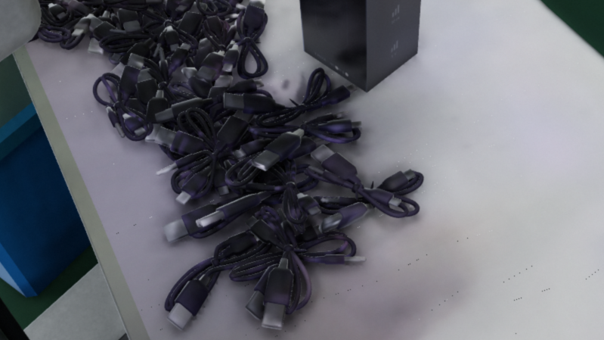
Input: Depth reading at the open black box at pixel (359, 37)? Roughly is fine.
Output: 22 in
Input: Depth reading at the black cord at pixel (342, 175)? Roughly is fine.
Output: 21 in
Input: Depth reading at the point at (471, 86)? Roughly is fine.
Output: 23 in
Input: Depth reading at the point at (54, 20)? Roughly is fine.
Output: 26 in
